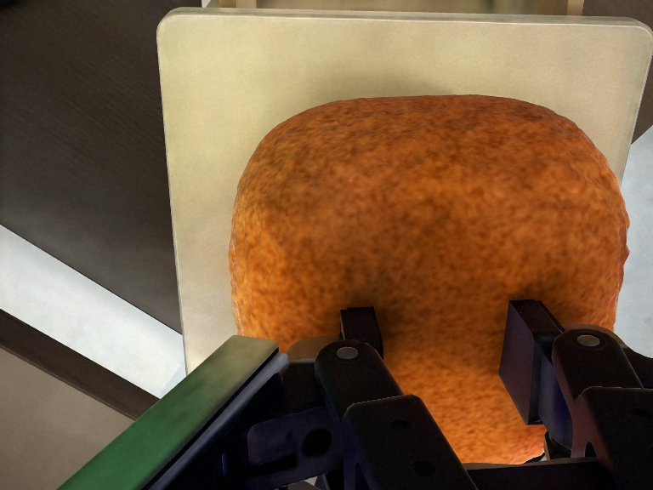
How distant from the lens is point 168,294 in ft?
1.210

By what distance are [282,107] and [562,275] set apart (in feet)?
0.332

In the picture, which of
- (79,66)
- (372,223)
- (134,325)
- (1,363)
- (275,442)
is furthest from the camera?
(134,325)

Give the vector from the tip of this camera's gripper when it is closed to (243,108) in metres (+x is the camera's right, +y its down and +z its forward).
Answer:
(-0.050, -0.058, 0.036)

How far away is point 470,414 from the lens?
16.9 centimetres

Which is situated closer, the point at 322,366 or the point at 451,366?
the point at 322,366

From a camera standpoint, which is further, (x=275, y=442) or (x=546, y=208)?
(x=546, y=208)

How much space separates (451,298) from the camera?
14.8 cm

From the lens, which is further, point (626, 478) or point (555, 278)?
point (555, 278)

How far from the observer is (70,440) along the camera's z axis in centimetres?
24.7

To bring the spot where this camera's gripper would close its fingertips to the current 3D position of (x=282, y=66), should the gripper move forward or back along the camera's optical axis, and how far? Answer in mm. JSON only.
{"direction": "forward", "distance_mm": 30}

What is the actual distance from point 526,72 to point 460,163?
7.7 cm

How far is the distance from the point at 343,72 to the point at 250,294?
82 millimetres

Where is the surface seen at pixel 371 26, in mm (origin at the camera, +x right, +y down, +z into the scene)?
(13, -64, 197)

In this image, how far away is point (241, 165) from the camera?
0.215 metres

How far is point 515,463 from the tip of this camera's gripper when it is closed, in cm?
5.4

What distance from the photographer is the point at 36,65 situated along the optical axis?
1.005 ft

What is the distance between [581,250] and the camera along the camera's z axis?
14.6 cm

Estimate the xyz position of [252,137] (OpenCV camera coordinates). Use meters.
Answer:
(-0.023, -0.034, 0.211)

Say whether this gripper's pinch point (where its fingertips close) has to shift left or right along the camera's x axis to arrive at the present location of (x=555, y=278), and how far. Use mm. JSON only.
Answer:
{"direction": "right", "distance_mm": 25}

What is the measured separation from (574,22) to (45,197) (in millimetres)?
260

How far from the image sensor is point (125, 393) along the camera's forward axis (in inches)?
9.74

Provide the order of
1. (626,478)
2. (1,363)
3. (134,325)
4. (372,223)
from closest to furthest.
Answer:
(626,478)
(372,223)
(1,363)
(134,325)

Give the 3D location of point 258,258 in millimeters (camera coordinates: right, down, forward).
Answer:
(-15, 3, 150)

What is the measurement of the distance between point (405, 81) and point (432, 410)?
98 mm

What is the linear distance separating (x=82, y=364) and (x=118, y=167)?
12.1 cm

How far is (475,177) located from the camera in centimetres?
14.1
